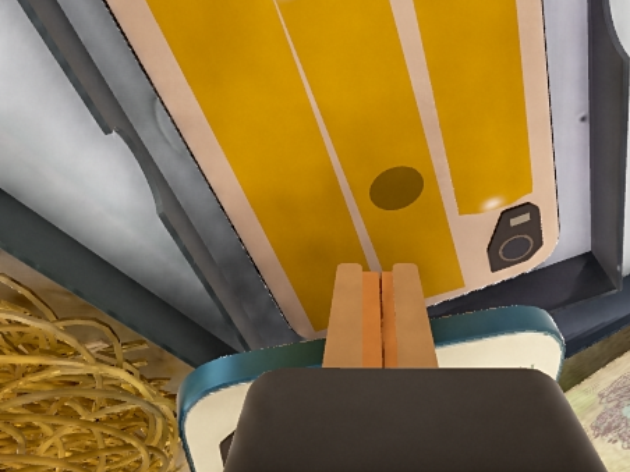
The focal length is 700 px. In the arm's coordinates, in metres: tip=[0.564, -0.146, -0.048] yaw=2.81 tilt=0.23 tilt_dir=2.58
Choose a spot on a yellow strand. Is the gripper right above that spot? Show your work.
Yellow strand: at (35, 418)
Where the gripper would land: (335, 172)
Offset right in the picture ≈ -0.077 m
Offset up in the picture ≈ -0.050 m
Picture right, in the arm's axes = (cos(yaw), sin(yaw)) = (cos(2.81), sin(2.81)) = (-0.946, 0.326)
Picture up, in the arm's axes = (-sin(yaw), cos(yaw)) = (-0.326, -0.946)
Move = offset right × picture right + offset up × picture up = -0.077 × (-0.946, 0.326) + (-0.050) × (-0.326, -0.946) = (0.089, 0.022) m
Target = tip + move = (0.564, -0.146) + (0.089, 0.022) = (0.653, -0.124) m
Distance to move = √(0.089² + 0.022²) = 0.092 m
Lined up (within 0.02 m)? 0.092 ≥ 0.02, so no
